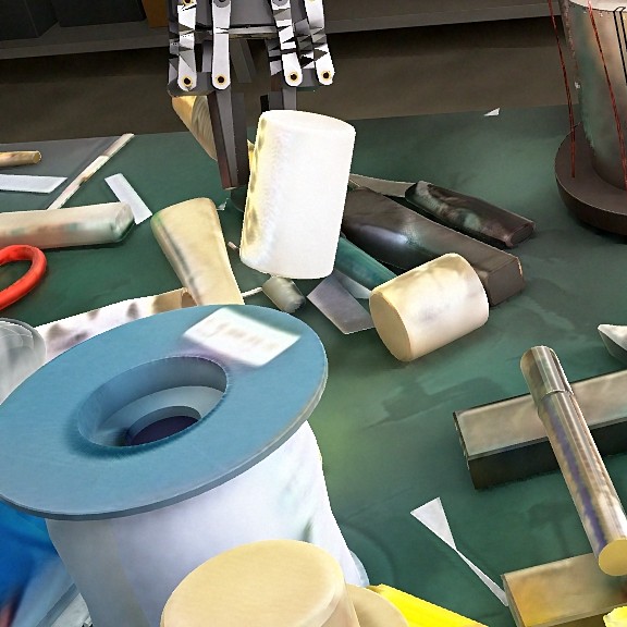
Q: Check whether the width of the large white mallet at 291,194 is under 10 cm.
A: yes
Q: What's the span of the large white mallet at 291,194 along its longest direction?
A: roughly 9.2 cm
Q: Which is the far one, the long cream bar at 182,224 or the large white mallet at 291,194?
A: the long cream bar
Q: What's the depth to the flat white bar at 23,224?
A: roughly 126.7 cm
